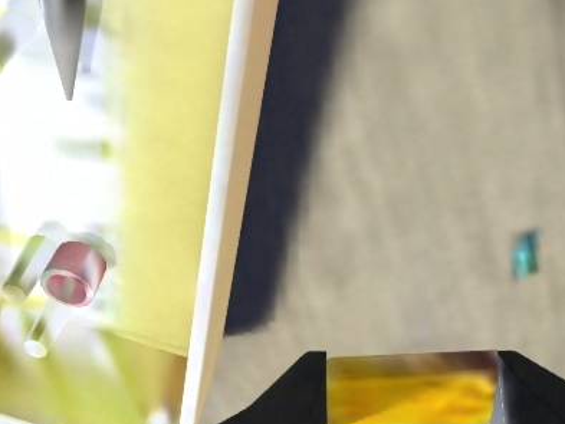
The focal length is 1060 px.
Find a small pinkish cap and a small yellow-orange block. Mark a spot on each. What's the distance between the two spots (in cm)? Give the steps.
Small pinkish cap: pixel (79, 276), depth ≈ 21.2 cm
Small yellow-orange block: pixel (410, 390), depth ≈ 14.9 cm
Gap across the image ≈ 6.4 cm
Depth gap = 21.2 − 14.9 = 6.3 cm
Straight-line distance = √(gap across the image² + depth gap²) = √(6.4² + 6.3²) = 9.0 cm
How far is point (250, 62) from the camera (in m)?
0.150
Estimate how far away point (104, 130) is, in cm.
19.3
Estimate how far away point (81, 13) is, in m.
0.166
